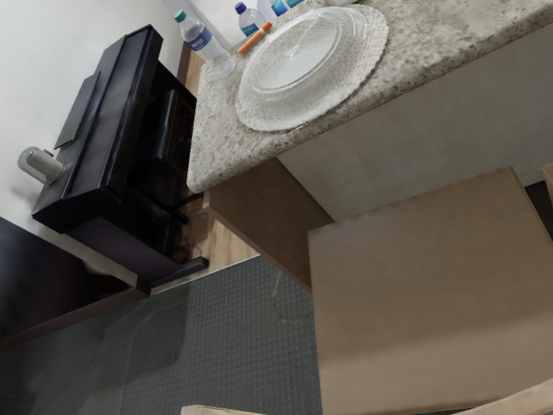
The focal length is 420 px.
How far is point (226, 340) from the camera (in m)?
1.855
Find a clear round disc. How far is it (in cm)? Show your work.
Position in the image: (298, 59)
Opposite edges: (241, 106), (363, 15)
Span in pixels = √((363 − 241)² + (106 − 15)²) = 152 px
Actual span ≈ 32.7 cm
Depth = focal length × actual span / span in pixels = 420 × 32.7 / 152 = 90.4 cm
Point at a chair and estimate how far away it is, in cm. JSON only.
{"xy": [466, 252], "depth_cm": 81.3}
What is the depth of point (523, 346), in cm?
67.8
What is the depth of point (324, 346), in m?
0.868
